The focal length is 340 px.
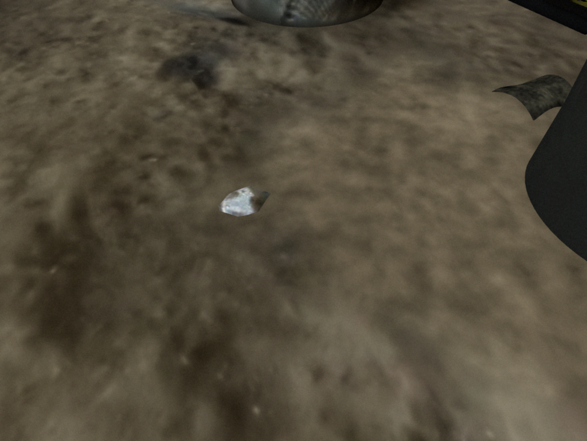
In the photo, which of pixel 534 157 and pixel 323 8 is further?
pixel 323 8

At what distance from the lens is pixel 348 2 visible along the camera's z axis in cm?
45.3

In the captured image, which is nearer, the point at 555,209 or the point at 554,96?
the point at 555,209

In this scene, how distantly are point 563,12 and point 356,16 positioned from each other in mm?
277

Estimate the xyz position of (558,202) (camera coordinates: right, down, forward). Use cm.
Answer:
(19.3, -1.3, 24.8)

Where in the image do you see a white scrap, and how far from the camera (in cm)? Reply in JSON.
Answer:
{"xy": [238, 202], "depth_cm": 27.6}

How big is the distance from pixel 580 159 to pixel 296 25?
1.269ft

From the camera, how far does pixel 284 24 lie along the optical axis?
47.7 centimetres

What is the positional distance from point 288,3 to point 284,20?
0.086ft

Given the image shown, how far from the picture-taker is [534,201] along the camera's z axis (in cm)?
27.4

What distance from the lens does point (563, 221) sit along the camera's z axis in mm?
248

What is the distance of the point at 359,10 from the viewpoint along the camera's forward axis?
18.70 inches

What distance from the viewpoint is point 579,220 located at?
23.6cm

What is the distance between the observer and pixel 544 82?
370 mm

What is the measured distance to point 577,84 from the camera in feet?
0.767

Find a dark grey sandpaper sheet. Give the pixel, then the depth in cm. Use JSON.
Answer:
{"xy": [548, 96], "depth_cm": 35.0}

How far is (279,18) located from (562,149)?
38.5 cm

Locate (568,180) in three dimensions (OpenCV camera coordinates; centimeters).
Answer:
(19.1, -2.8, 23.6)

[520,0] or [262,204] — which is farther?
[520,0]
